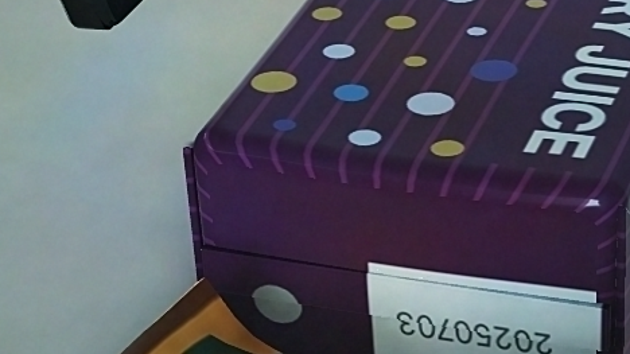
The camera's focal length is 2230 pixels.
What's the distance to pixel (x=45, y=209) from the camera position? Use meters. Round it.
0.30
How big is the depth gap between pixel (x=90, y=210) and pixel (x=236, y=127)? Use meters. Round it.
0.05
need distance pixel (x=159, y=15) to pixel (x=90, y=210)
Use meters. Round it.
0.06
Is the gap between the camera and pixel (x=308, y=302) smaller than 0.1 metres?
no
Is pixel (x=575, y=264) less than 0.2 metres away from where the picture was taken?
no
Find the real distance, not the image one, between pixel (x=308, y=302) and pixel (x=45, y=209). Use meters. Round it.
0.06
